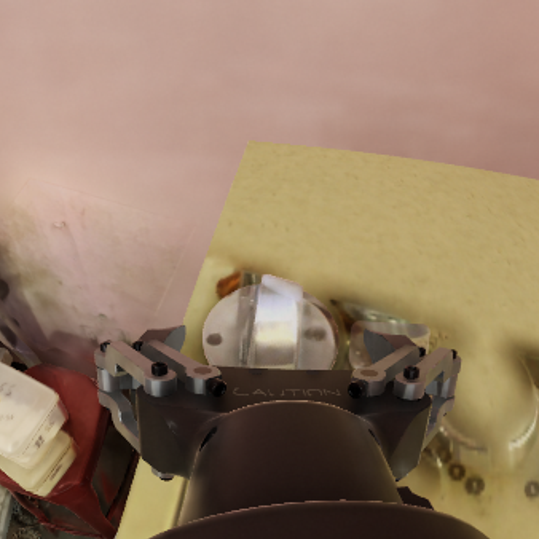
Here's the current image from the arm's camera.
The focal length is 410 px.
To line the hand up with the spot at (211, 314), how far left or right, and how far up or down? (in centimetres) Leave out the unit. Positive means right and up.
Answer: [-3.9, 0.3]
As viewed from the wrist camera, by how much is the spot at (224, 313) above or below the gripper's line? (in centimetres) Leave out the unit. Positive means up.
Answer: 0.3
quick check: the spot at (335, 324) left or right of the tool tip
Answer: right
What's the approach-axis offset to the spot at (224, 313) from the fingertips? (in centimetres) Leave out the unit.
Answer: 2.1
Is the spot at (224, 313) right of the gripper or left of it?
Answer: left
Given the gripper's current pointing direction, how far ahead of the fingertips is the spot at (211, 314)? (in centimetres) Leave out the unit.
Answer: 2.0
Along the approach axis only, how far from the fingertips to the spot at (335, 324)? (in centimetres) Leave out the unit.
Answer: 1.6
